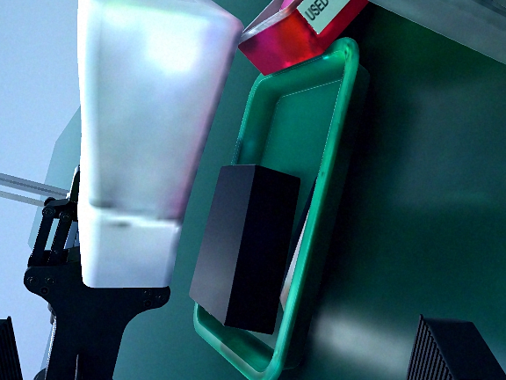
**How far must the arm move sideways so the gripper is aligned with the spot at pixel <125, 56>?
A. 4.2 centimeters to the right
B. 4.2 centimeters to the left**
B.

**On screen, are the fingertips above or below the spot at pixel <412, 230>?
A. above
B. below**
B.

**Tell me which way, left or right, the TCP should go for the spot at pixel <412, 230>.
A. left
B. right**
B.

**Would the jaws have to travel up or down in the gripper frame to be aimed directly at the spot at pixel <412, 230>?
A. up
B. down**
B.

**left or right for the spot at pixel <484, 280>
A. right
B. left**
A.

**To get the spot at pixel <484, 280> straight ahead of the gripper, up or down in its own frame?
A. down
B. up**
A.

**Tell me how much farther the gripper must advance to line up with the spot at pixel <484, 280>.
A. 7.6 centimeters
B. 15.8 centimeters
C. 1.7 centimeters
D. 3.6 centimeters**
B.

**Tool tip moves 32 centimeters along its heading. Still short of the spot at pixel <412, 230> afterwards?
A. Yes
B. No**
B.

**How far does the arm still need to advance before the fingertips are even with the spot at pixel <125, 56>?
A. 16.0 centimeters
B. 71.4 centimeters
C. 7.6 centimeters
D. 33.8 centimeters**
A.

